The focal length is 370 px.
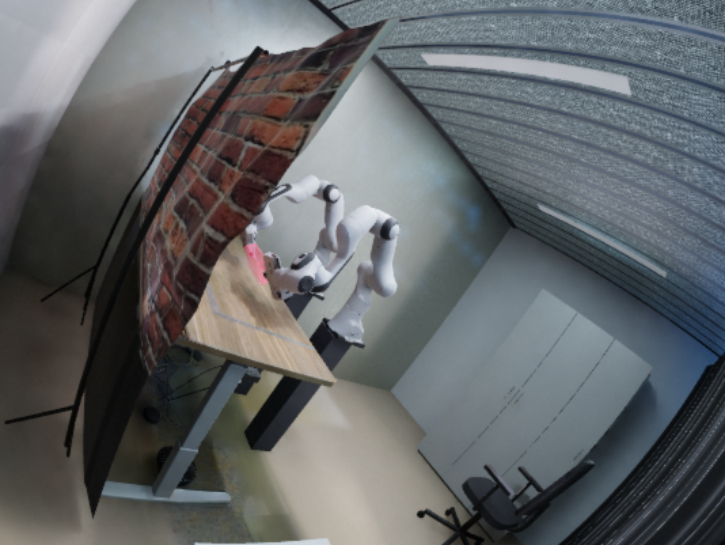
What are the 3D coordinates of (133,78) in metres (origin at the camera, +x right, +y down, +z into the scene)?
(-1.282, -1.129, 1.590)

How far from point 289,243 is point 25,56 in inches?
84.09

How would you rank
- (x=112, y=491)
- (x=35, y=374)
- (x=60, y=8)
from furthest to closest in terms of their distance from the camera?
1. (x=35, y=374)
2. (x=112, y=491)
3. (x=60, y=8)

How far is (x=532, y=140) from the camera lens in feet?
6.338

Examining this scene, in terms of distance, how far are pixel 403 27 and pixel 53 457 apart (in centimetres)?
261.3

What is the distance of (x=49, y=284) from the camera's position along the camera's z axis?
1753mm

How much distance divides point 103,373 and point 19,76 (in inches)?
41.07

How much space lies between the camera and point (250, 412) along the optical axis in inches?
86.19

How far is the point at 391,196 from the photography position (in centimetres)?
292.6

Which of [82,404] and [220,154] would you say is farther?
[82,404]

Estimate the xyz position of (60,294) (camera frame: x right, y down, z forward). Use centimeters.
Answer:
(-193.2, 10.8, 177.4)

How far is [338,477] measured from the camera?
2.122 metres

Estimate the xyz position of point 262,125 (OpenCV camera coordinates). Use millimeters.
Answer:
(-226, -339, 772)

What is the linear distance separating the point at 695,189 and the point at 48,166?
10.816ft

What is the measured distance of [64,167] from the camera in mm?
1573

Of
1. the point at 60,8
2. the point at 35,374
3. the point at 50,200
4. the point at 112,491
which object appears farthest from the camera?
the point at 50,200

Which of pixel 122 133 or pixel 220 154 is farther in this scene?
pixel 122 133

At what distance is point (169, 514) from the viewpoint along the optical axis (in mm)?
1131

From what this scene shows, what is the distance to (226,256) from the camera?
179.2 centimetres

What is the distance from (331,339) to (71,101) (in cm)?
200.8

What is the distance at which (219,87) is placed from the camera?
5.114 ft

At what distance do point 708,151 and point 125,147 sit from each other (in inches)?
110.68

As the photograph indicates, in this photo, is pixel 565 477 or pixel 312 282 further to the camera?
pixel 565 477
